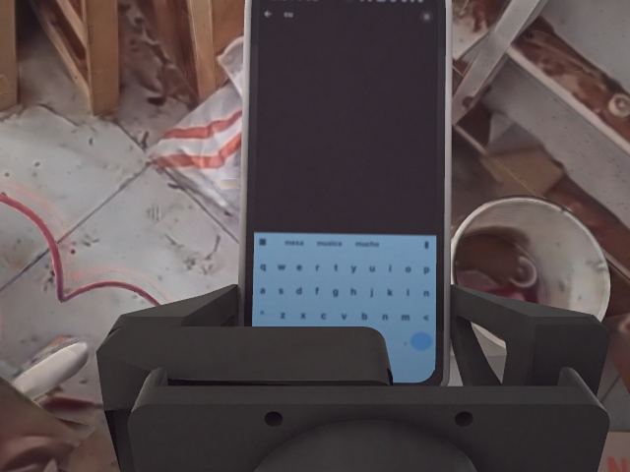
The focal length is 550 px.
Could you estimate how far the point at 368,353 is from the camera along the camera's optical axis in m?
0.13

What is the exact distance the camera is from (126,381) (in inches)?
5.23

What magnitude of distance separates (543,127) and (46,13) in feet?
3.91

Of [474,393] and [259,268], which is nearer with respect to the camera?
[474,393]

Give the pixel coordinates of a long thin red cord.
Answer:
(105, 284)

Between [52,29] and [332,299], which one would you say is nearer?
[332,299]

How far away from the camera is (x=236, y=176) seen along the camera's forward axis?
3.757ft

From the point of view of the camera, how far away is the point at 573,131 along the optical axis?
108.1 cm

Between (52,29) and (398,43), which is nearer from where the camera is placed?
(398,43)

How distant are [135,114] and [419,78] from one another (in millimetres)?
1276

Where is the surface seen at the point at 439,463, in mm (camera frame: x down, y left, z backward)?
(45, -25, -109)

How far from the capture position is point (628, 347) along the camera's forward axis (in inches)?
48.14

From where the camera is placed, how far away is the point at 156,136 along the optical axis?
1362mm

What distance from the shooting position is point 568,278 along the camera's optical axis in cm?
107.2

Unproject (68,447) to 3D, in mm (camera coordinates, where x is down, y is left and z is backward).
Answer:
(299, 347, -778)

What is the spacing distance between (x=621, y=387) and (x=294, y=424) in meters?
1.40

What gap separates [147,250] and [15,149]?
40.8 centimetres

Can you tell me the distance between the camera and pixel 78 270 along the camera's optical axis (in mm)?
1257
